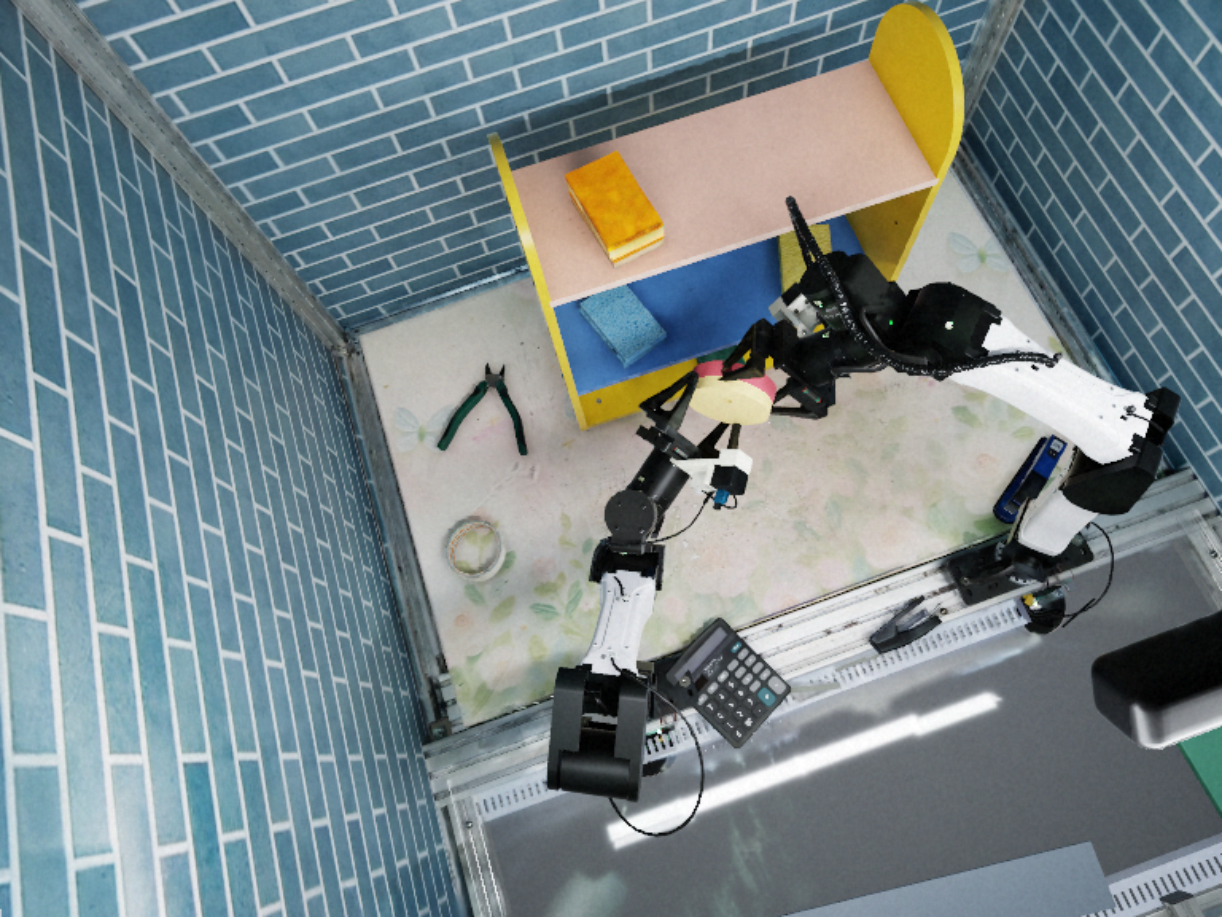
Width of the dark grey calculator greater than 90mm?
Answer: Yes.
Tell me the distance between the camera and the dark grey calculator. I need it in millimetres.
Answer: 1163
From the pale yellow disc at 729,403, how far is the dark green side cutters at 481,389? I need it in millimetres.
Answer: 533
